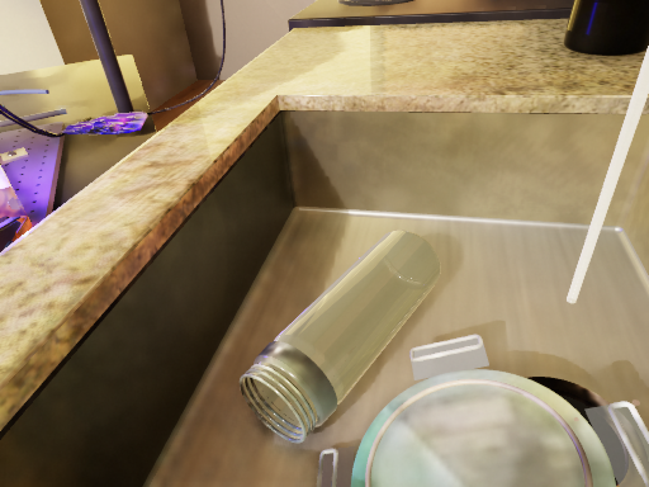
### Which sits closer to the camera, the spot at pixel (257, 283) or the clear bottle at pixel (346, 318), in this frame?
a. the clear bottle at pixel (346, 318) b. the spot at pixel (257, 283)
a.

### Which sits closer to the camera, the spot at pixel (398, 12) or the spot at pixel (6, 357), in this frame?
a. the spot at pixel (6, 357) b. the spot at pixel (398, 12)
a.

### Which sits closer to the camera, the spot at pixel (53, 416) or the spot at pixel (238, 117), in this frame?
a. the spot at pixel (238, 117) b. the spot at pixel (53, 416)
b.

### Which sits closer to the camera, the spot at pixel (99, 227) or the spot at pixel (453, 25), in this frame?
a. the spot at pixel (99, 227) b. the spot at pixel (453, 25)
a.

